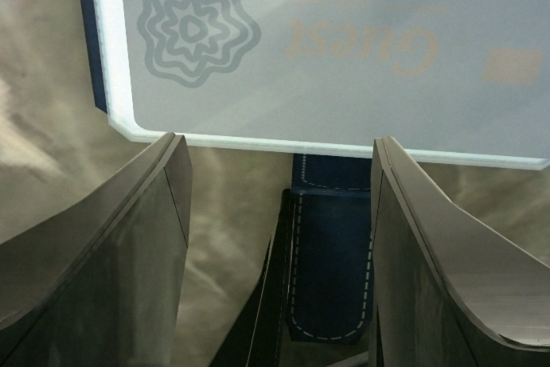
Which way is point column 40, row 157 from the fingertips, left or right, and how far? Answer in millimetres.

56 millimetres to the left

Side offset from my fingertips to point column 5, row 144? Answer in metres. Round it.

0.06 metres to the left

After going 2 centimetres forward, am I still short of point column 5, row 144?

yes

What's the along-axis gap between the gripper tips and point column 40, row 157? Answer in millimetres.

~31 millimetres

